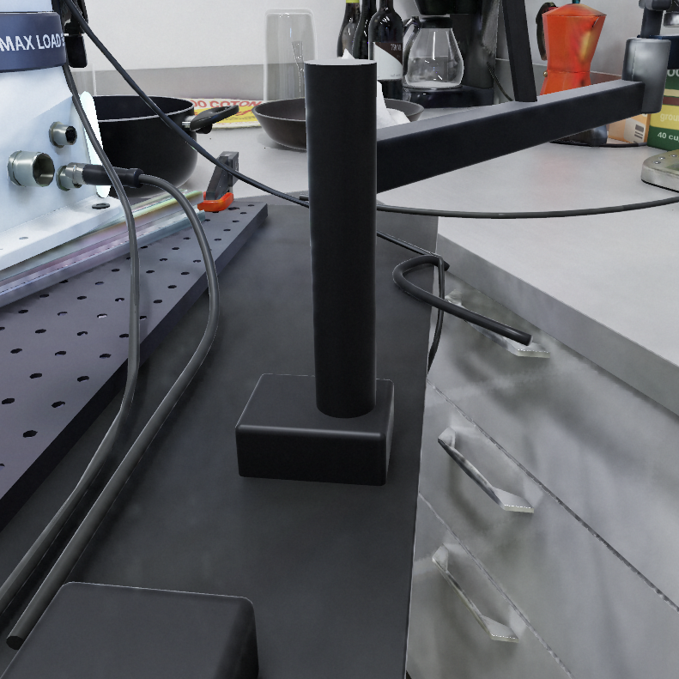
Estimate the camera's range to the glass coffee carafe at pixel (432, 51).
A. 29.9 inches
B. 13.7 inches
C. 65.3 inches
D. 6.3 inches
C.
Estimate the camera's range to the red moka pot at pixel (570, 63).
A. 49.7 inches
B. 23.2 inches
A.
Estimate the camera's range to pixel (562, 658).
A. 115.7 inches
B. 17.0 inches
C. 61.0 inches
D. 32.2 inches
D.
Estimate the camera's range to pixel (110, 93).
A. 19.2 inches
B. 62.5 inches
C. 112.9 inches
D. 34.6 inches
B.
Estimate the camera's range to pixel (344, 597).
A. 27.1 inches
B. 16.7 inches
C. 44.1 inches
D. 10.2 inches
D.
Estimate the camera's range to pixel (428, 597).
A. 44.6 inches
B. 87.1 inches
A.
